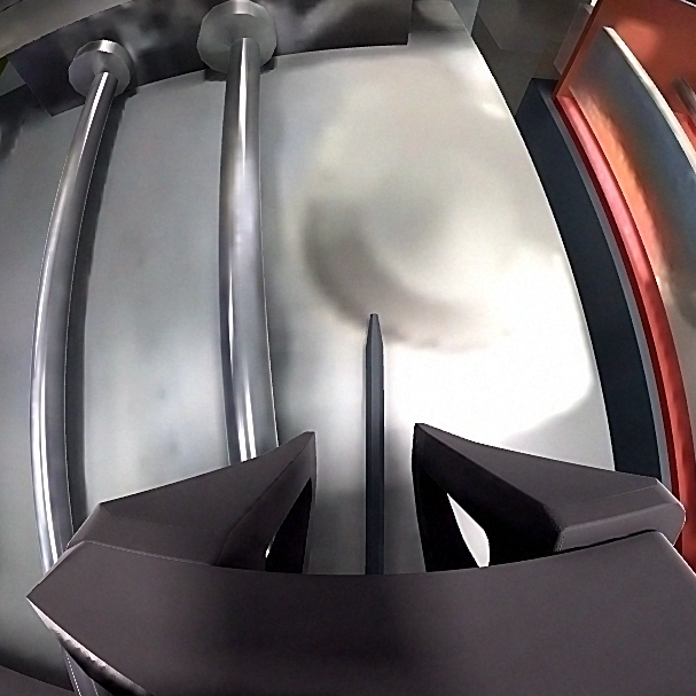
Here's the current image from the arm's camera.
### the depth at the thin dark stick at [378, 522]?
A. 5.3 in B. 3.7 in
A. 5.3 in

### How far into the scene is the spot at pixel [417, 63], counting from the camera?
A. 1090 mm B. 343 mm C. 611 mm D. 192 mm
D. 192 mm

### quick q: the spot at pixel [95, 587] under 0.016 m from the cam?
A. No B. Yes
A. No

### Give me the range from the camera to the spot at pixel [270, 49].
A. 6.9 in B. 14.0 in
A. 6.9 in

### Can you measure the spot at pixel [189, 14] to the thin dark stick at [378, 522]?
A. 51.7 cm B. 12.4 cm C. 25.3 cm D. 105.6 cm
C. 25.3 cm

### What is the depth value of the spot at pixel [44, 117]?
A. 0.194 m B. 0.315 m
A. 0.194 m

